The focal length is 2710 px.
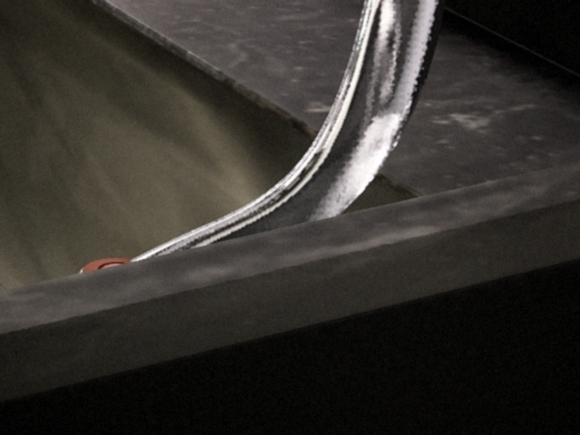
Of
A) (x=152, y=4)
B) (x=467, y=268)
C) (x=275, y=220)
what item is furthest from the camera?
(x=152, y=4)

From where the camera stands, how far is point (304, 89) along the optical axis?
0.804 m

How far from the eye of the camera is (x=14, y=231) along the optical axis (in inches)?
37.00

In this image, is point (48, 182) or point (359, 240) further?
point (48, 182)

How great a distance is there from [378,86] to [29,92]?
0.355 metres

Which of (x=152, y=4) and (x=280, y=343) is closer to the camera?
(x=280, y=343)

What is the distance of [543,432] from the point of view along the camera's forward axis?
468 mm

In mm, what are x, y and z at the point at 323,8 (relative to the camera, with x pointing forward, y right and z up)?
(869, 11, 67)

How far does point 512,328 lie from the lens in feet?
1.492

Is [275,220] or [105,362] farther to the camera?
[275,220]

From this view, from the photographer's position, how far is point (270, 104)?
792 mm

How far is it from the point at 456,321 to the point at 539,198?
0.045 m

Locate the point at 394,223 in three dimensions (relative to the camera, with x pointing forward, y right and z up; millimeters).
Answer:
(469, 18, -1)

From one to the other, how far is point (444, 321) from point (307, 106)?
350 mm

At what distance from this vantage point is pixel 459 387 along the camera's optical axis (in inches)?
17.83

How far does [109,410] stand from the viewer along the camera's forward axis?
412mm

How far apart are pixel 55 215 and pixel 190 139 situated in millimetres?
98

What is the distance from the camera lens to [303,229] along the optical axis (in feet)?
1.526

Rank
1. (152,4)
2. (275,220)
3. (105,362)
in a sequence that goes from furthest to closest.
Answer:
(152,4) → (275,220) → (105,362)

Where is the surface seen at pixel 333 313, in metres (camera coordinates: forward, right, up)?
(0.435, 0.007, -0.015)

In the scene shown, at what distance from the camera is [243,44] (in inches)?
32.88

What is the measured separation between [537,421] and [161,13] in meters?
0.412

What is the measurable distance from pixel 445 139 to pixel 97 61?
0.484 ft
